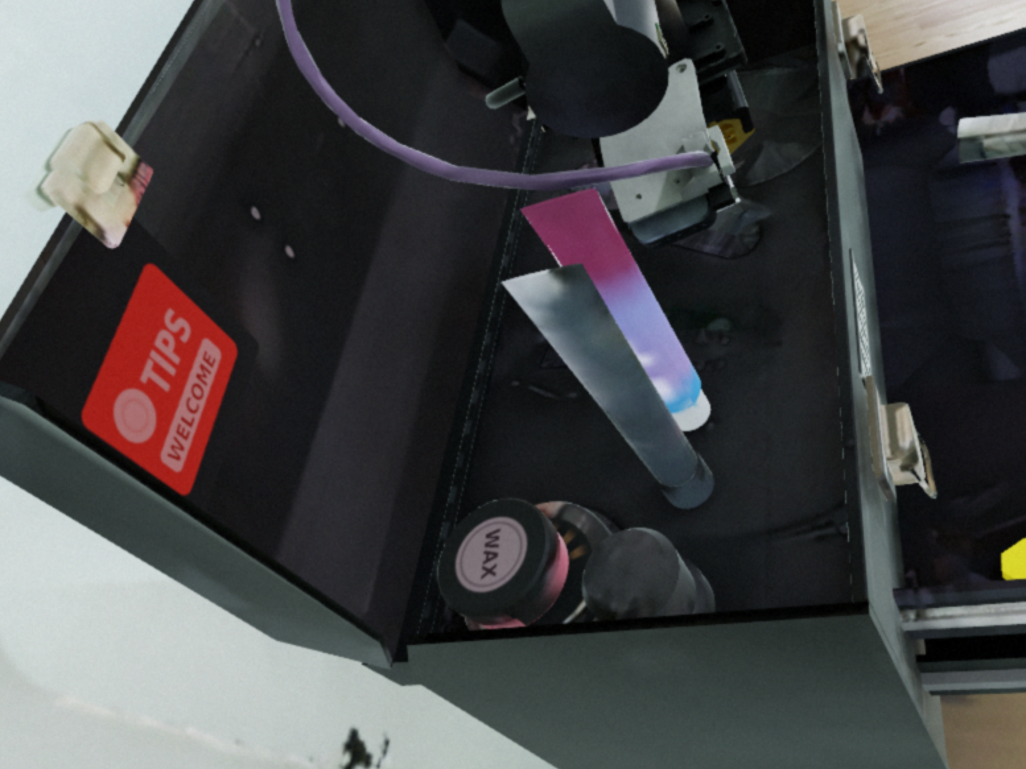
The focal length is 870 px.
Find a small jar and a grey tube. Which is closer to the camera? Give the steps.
Small jar: at (490, 571), depth ≈ 40.9 cm
Grey tube: at (592, 327), depth ≈ 34.1 cm
Compare the depths: 34.1 < 40.9
Answer: grey tube
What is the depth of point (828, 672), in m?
0.369
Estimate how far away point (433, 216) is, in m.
0.572
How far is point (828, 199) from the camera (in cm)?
43.9
